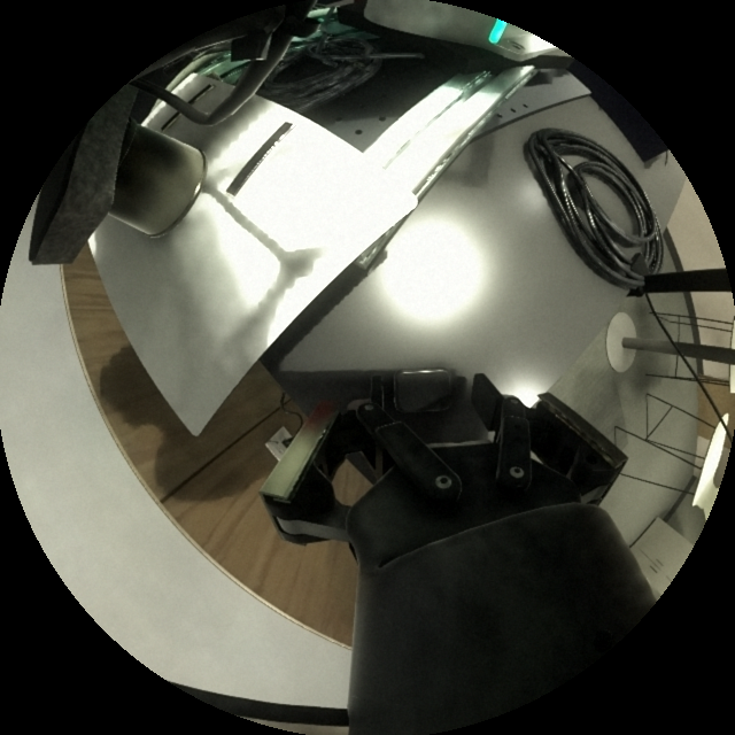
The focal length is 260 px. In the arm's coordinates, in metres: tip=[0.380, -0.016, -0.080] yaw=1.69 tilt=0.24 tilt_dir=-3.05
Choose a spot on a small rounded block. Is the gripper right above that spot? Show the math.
Small rounded block: at (412, 393)
Where the gripper would land: (425, 380)
Gap right in the picture: about -0.009 m
Gap up in the picture: about -0.009 m
Picture right, in the arm's axes = (cos(yaw), sin(yaw)) = (cos(1.69), sin(1.69)) = (-0.119, 0.993)
Picture up, in the arm's axes = (-sin(yaw), cos(yaw)) = (-0.993, -0.119)
Move = gap right * picture right + gap up * picture up = -0.009 * (-0.119, 0.993) + (-0.009) * (-0.993, -0.119) = (0.010, -0.008) m
Target = tip + move = (0.380, -0.016) + (0.010, -0.008) = (0.390, -0.024) m
Length of the move = sqrt(0.010^2 + (-0.008)^2) = 0.013 m
Lined up (within 0.02 m)? 0.013 < 0.02, so yes
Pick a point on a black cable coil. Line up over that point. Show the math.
Black cable coil: at (561, 200)
Where the gripper would land: (425, 380)
Gap right in the picture: about 0.131 m
Gap up in the picture: about 0.154 m
Picture right, in the arm's axes = (cos(yaw), sin(yaw)) = (cos(1.69), sin(1.69)) = (-0.119, 0.993)
Picture up, in the arm's axes = (-sin(yaw), cos(yaw)) = (-0.993, -0.119)
Move = gap right * picture right + gap up * picture up = 0.131 * (-0.119, 0.993) + 0.154 * (-0.993, -0.119) = (-0.169, 0.112) m
Target = tip + move = (0.380, -0.016) + (-0.169, 0.112) = (0.211, 0.096) m
Length of the move = sqrt((-0.169)^2 + 0.112^2) = 0.203 m
Already lined up (within 0.02 m)? 0.203 >= 0.02, so no
